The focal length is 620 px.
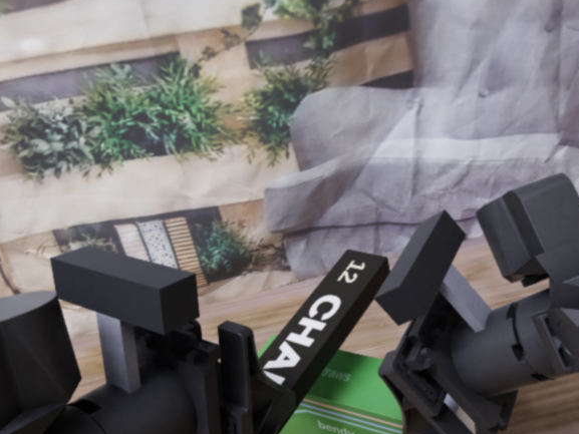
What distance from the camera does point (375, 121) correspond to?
0.778 metres

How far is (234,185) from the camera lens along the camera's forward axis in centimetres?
76.4

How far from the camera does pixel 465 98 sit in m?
0.756

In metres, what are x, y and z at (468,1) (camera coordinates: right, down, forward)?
(0.206, -0.249, 0.709)

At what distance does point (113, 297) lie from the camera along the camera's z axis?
0.329 m

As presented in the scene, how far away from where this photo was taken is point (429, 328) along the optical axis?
434 millimetres

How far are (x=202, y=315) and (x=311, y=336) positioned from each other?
1.263 ft

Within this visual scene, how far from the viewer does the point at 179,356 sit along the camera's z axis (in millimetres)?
367

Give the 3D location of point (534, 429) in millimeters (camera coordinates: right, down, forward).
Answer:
(227, 198, 556)

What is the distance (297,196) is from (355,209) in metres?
0.097

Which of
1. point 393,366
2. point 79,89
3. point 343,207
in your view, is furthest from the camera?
point 343,207

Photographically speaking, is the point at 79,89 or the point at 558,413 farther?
the point at 79,89

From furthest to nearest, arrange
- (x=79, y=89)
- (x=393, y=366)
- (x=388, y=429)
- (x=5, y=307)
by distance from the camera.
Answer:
(x=79, y=89) > (x=388, y=429) > (x=393, y=366) > (x=5, y=307)

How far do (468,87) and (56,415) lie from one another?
2.022 feet

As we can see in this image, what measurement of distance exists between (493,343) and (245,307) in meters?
0.486

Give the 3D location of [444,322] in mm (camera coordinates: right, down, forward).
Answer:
(113, 77, 444)

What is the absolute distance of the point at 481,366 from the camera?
0.408m

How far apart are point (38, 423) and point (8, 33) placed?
0.502m

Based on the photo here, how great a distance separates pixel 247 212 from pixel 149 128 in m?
0.156

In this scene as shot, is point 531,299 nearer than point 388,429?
Yes

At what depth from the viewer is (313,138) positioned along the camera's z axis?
746 mm

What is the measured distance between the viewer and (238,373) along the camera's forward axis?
1.211 ft

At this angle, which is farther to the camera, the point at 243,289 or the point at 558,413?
the point at 243,289
